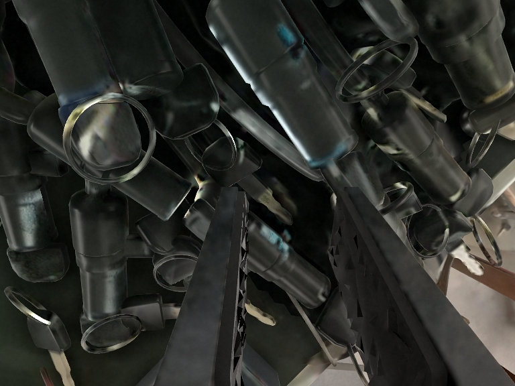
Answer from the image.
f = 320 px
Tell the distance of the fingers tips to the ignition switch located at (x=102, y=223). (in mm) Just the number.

73

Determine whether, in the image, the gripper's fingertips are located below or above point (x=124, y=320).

above

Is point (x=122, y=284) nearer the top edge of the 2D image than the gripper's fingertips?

no

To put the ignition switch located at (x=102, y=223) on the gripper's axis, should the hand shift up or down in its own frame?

down

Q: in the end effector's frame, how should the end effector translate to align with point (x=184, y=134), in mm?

33 to the left, then 19 up

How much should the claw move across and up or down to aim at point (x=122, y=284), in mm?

68 to the left, then 49 down

